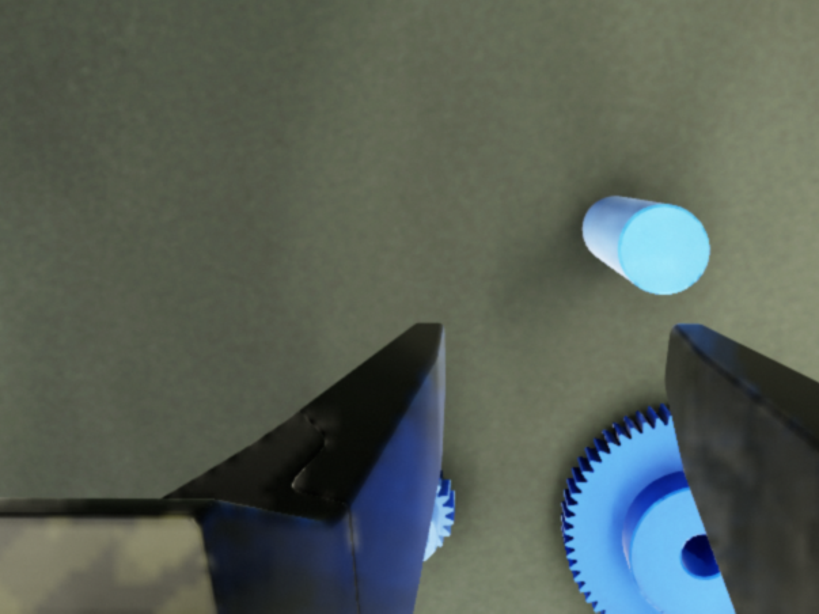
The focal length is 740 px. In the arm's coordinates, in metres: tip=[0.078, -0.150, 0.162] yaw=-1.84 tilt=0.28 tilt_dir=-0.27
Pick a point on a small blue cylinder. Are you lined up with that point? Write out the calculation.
Small blue cylinder: at (674, 258)
Spot straight below the gripper: (526, 285)
Offset right in the image ≈ 0.024 m
Offset up in the image ≈ 0.012 m
Image right, in the arm's axes = (cos(yaw), sin(yaw)) = (cos(-1.84), sin(-1.84)) = (-0.266, -0.964)
Image up, in the arm's axes = (-sin(yaw), cos(yaw)) = (0.964, -0.266)
Move = offset right × image right + offset up × image up = 0.024 × (-0.266, -0.964) + 0.012 × (0.964, -0.266) = (0.005, -0.026) m
Target = tip + move = (0.078, -0.150) + (0.005, -0.026) = (0.083, -0.176) m
Length of the move = √(0.005² + (-0.026)²) = 0.026 m
Lined up (within 0.02 m)? 0.026 ≥ 0.02, so no
